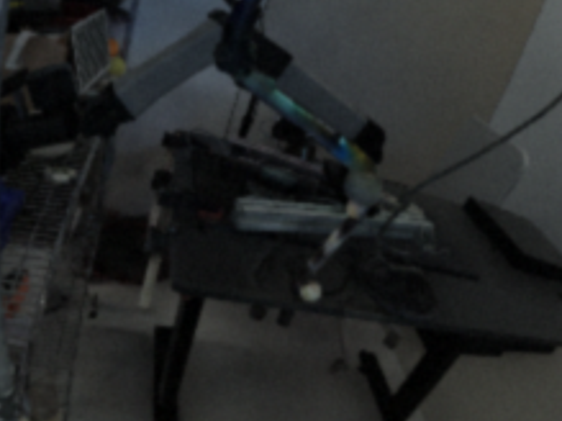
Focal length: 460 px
estimated depth of the dark flat slab near (527, 250) (inches)	43.2
point (322, 237) camera distance (inches)	32.5
3D dist point (547, 293) to the dark flat slab near (527, 250) (inches)	5.0
point (547, 293) depth from viewpoint (inches)	41.4
point (57, 78) z distance from camera (inches)	23.1
